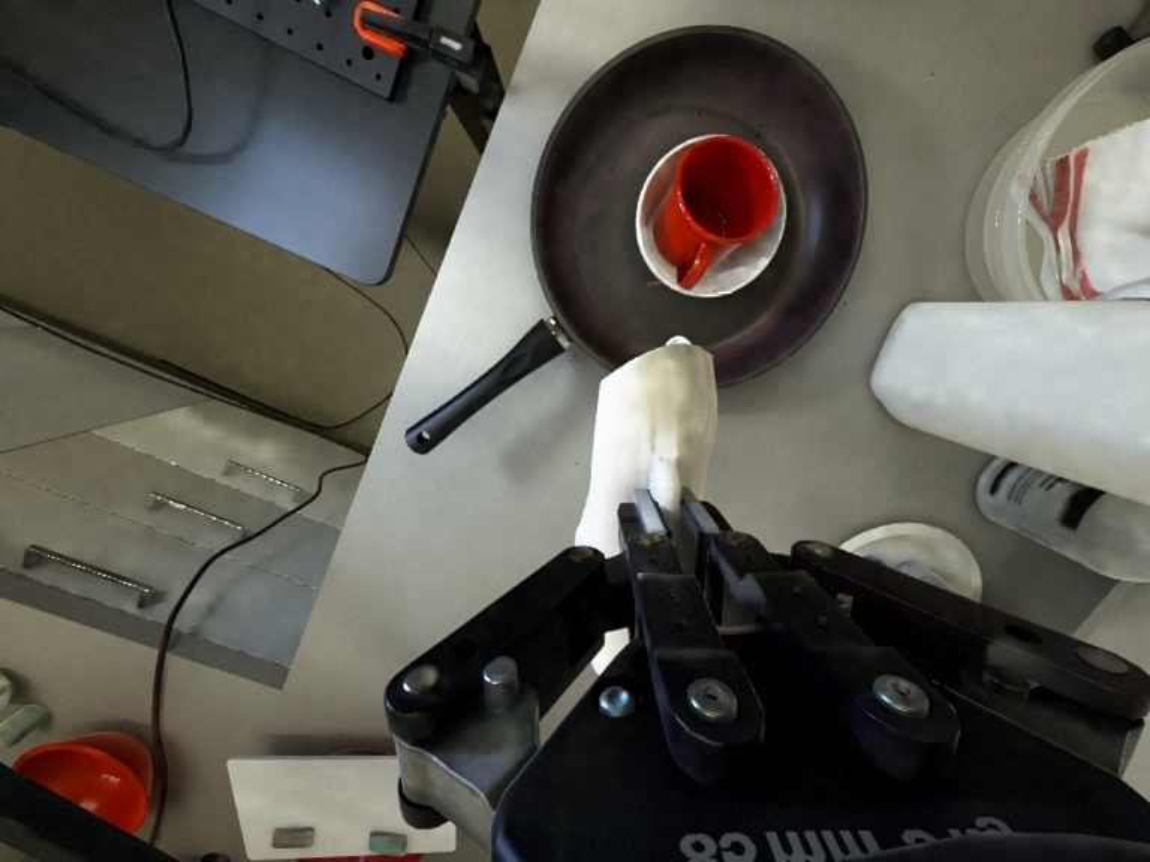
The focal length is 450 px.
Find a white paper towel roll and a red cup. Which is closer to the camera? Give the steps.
White paper towel roll: at (1027, 379), depth ≈ 34.2 cm
Red cup: at (707, 211), depth ≈ 45.5 cm
Depths: 34.2 < 45.5
Closer: white paper towel roll
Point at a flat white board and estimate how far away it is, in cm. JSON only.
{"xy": [364, 817], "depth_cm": 60.2}
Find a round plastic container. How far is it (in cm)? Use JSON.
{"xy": [992, 190], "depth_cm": 43.6}
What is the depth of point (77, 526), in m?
0.728
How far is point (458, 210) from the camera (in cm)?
129.8
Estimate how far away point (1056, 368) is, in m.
0.325
